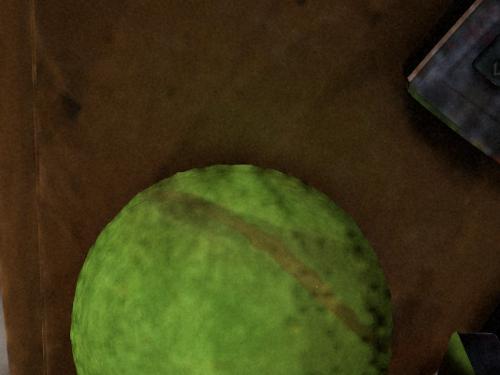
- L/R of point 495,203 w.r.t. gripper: Right.
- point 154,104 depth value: 11.6 cm.
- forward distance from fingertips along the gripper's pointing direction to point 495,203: 2.9 cm.
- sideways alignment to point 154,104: 1.2 cm to the left.
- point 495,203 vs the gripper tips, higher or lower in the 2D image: Higher.
